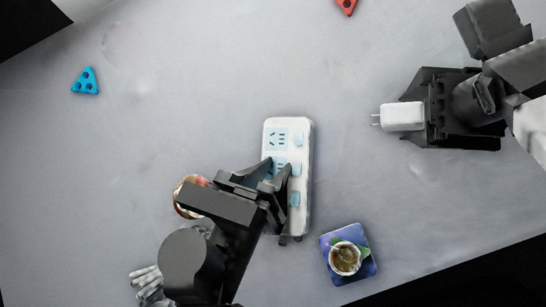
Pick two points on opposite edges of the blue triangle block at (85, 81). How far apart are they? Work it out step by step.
True span: about 4.7 cm
Edges: (84, 93), (87, 66)
Span in pixels = sqrt((87 - 84)^2 + (93 - 66)^2) = 27 px
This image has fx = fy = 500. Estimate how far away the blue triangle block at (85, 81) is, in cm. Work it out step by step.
Distance = focal length * true span / span in pixels = 500 * 4.7 / 27 = 87.0 cm
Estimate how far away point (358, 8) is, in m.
0.732
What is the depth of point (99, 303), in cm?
79.6
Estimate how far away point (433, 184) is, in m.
0.668
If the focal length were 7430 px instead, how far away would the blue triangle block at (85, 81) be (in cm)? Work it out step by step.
Distance = focal length * true span / span in pixels = 7430 * 4.7 / 27 = 1293.4 cm
